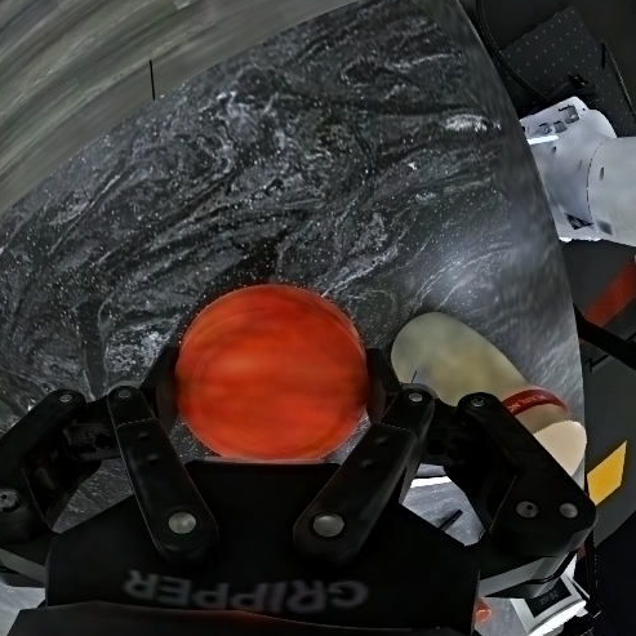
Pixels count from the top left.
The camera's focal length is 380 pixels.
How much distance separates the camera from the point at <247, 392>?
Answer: Roughly 13.2 centimeters from the viewpoint.
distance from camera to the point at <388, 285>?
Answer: That's 29.9 centimeters.
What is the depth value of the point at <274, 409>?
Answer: Somewhere near 13.5 centimeters.
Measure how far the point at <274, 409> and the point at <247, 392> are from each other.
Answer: Around 1.2 centimeters, point to point.
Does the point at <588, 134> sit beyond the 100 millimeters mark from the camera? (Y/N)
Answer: Y
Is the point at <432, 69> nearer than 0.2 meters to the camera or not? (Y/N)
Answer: N
